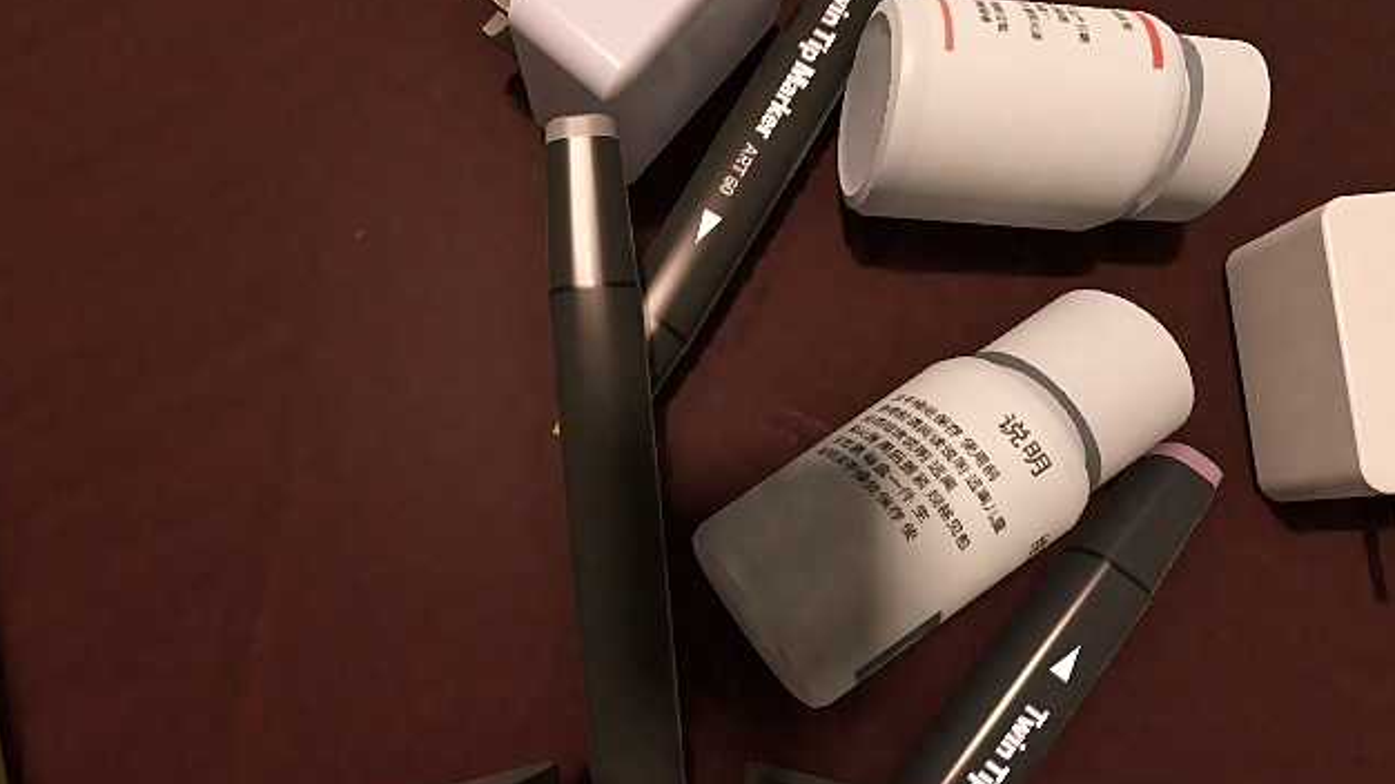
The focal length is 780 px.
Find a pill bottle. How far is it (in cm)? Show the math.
Location: (1019, 439)
Edge pixels: (742, 630), (1165, 328)
Apparent size = √((1165 - 742)² + (630 - 328)²) = 520 px
Real size ≈ 7.9 cm
Distance = focal length × real size / apparent size = 780 × 7.9 / 520 = 11.8 cm
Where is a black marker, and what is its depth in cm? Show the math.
Location: (631, 727)
Edge pixels: (566, 521), (661, 512)
Apparent size = √((661 - 566)² + (521 - 512)²) = 95 px
Real size ≈ 1.5 cm
Distance = focal length × real size / apparent size = 780 × 1.5 / 95 = 12.3 cm
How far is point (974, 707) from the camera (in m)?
0.129
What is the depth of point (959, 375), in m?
0.121
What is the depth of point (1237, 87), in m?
0.121
